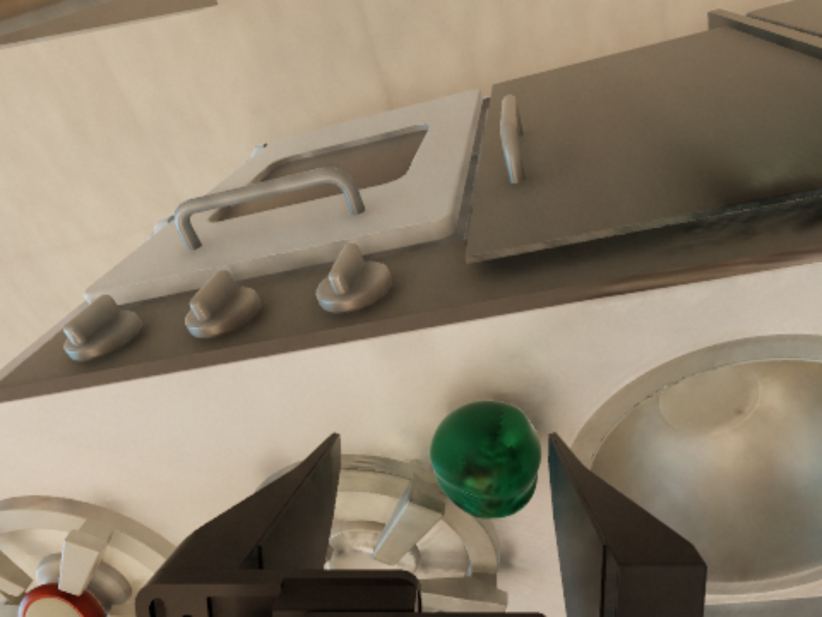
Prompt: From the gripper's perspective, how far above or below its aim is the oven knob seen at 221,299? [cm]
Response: 4.0 centimeters up.

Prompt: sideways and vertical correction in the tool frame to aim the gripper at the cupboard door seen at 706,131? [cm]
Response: You'd move 13.9 centimeters right and 12.7 centimeters up.

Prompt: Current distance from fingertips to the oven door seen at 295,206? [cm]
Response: It's 24.5 centimeters.

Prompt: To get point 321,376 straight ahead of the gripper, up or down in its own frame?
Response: The gripper should go up.

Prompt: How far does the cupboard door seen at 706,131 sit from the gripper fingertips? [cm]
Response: Approximately 23.1 centimeters.

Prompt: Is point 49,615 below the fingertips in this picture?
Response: Yes.

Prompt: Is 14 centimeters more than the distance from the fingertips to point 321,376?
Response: yes

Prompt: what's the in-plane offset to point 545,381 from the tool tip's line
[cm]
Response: Shift 4.0 centimeters right and 1.6 centimeters up.

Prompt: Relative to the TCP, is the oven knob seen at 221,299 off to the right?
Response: no

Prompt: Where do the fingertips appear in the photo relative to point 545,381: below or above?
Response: In the photo, the fingertips are below point 545,381.

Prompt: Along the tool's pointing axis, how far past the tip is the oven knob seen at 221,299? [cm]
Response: 8.7 centimeters more.

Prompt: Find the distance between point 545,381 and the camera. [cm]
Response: It's about 23.1 centimeters away.

